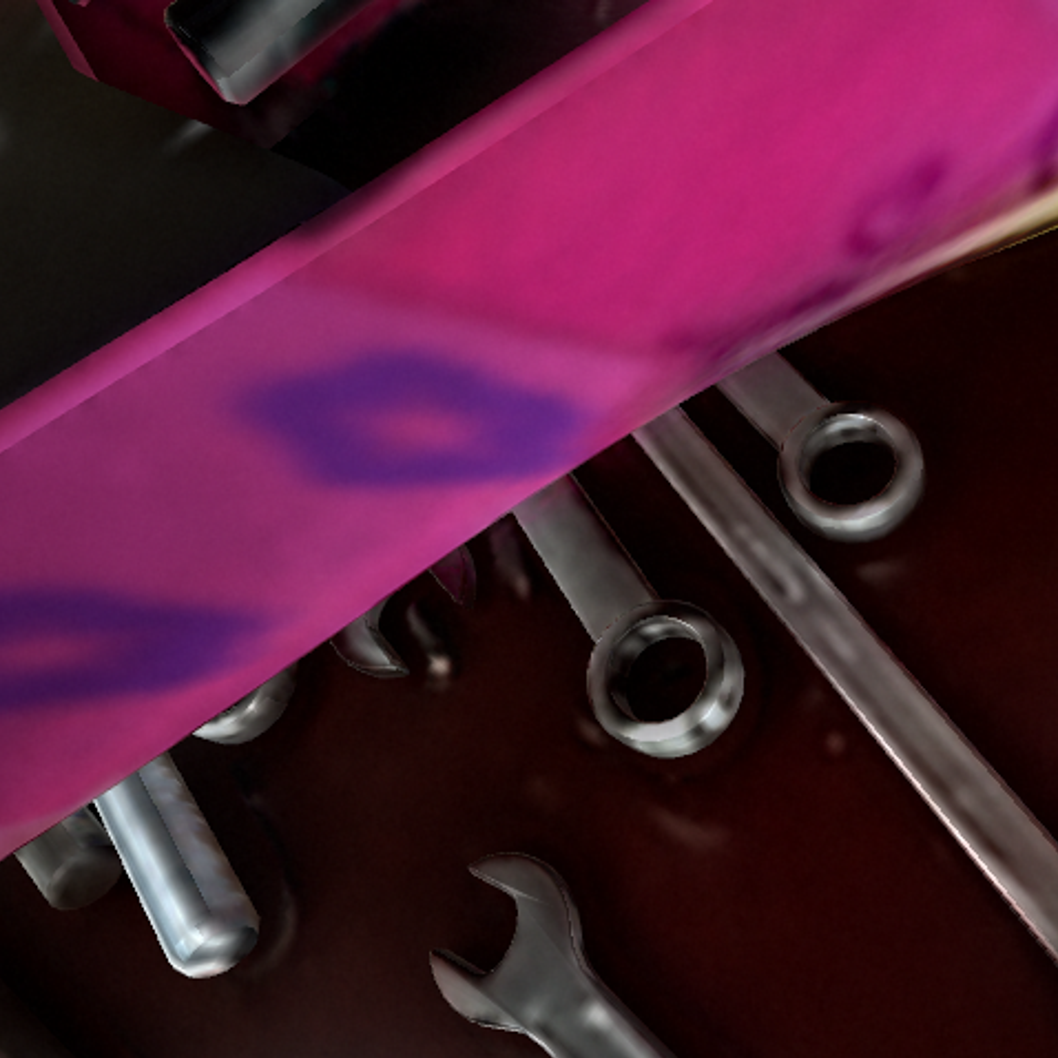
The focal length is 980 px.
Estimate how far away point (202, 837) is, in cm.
13.7
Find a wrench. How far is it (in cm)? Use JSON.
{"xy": [811, 430], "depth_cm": 12.7}
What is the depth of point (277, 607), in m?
0.062
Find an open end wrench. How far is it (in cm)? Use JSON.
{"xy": [572, 1030], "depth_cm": 11.0}
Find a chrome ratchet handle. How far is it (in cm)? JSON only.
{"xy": [151, 853], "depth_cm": 13.3}
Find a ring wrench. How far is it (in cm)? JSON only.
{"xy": [1043, 864], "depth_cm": 9.9}
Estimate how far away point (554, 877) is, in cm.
11.9
